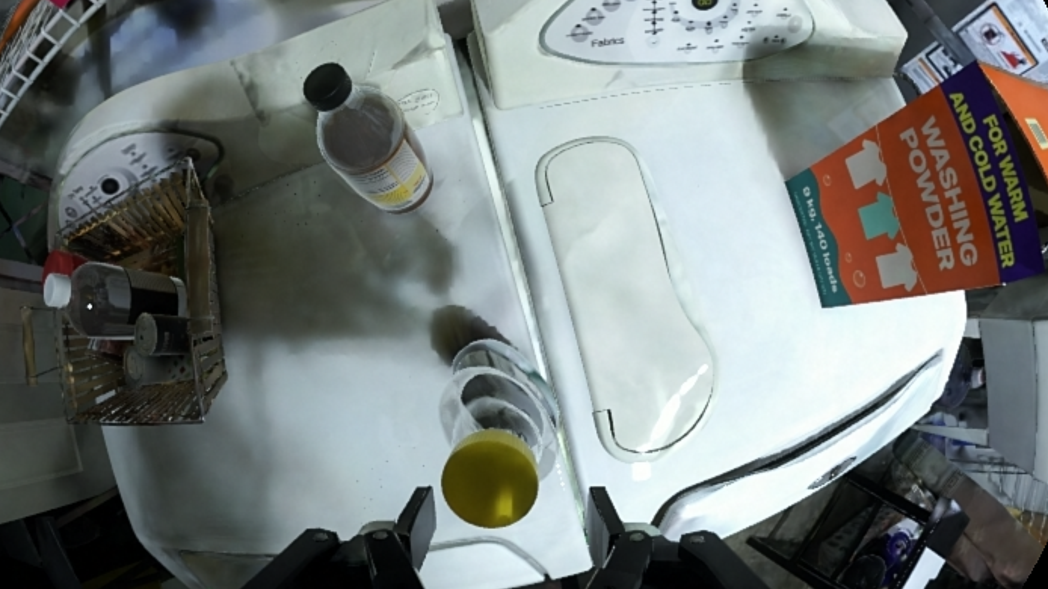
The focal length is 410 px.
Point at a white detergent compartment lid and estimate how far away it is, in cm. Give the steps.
Position in the image: (613, 231)
Endpoints: (569, 309), (671, 283)
Span in the image = √((671 - 569)² + (309 - 283)²) = 105 px
Real span ≈ 9.9 cm
Depth = focal length × real span / span in the image = 410 × 9.9 / 105 = 38.7 cm
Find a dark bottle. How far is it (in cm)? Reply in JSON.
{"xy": [94, 292], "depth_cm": 22.4}
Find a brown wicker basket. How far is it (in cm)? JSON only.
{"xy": [198, 249], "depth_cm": 24.3}
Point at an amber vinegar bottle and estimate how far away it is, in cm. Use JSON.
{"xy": [388, 181], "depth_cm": 30.1}
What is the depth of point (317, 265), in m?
0.385
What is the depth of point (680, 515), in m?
0.358
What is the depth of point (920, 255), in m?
0.220
